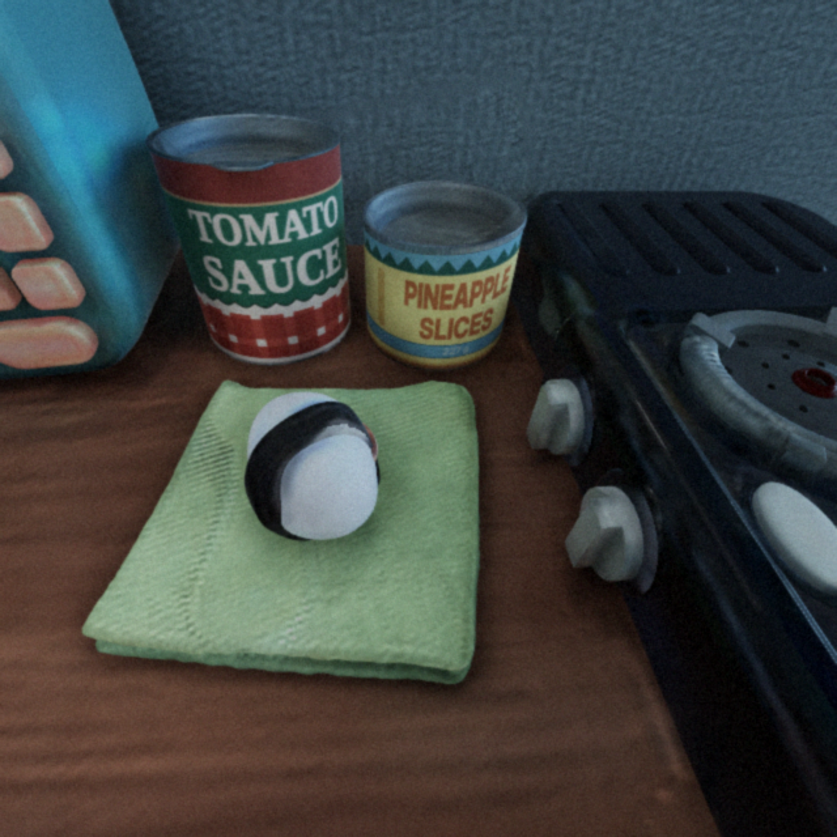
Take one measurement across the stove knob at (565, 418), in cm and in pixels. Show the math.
True size ~ 1.9 cm
Edge pixels: (533, 408), (584, 425)
Apparent size = sqrt((584 - 533)**2 + (425 - 408)**2) = 54 px
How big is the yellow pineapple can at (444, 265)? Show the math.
True size ~ 8.9 cm
Edge pixels: (444, 180), (444, 371)
Apparent size = 371 - 180 = 191 px
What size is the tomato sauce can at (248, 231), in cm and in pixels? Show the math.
True size ~ 10.4 cm
Edge pixels: (241, 113), (256, 364)
Apparent size = sqrt((256 - 241)**2 + (364 - 113)**2) = 251 px
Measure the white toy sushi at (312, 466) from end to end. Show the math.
True size ~ 4.5 cm
Edge pixels: (312, 392), (312, 540)
Apparent size = 540 - 392 = 148 px
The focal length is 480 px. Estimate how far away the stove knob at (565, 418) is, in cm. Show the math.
Distance from the camera = focal length * true size / apparent size = 480 * 1.9 / 54 = 16.9 cm
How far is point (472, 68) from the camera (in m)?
0.242
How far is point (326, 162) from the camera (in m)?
0.171
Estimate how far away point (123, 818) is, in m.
0.109
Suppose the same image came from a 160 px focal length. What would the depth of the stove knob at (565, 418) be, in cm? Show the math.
Distance from the camera = focal length * true size / apparent size = 160 * 1.9 / 54 = 5.6 cm
